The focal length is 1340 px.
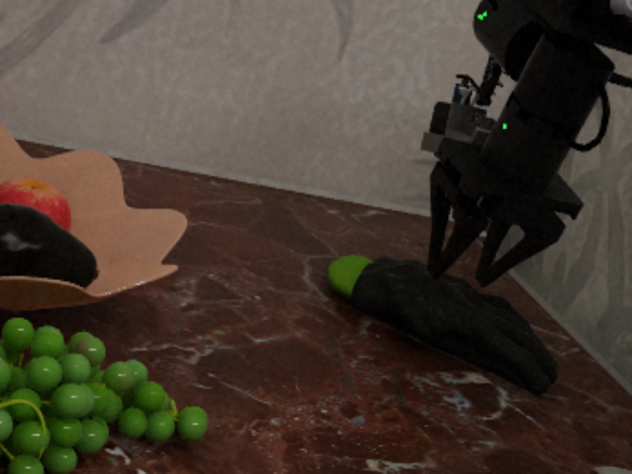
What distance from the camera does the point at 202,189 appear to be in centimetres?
123.0

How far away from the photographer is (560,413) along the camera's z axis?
1070mm

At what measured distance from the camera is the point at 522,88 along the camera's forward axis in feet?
3.11

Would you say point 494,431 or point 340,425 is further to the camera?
point 494,431

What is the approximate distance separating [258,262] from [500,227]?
212 mm

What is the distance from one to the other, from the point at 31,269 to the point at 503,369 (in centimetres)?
41.3

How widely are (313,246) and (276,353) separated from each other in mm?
233

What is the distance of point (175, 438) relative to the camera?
0.83 metres

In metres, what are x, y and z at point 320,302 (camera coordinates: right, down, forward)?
(0.004, 0.053, 1.097)

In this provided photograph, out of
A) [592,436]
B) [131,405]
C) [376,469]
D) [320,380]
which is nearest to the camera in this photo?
[131,405]

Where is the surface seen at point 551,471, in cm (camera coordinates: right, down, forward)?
(17.2, 17.1, 97.2)

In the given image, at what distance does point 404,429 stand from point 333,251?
0.960ft

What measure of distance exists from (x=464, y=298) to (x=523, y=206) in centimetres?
16.2

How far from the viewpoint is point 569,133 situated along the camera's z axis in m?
0.95

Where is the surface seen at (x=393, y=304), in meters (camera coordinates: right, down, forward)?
(0.062, 0.054, 1.073)

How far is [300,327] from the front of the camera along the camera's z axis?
40.91 inches

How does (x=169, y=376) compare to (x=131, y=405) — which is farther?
(x=169, y=376)

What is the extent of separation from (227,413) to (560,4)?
1.149ft

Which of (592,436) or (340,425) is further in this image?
(592,436)

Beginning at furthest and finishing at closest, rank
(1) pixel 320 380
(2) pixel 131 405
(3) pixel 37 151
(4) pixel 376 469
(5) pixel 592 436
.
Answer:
(3) pixel 37 151, (5) pixel 592 436, (1) pixel 320 380, (4) pixel 376 469, (2) pixel 131 405

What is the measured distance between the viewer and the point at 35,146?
3.866ft

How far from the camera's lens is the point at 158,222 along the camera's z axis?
969 mm

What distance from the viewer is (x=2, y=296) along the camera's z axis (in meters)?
0.83
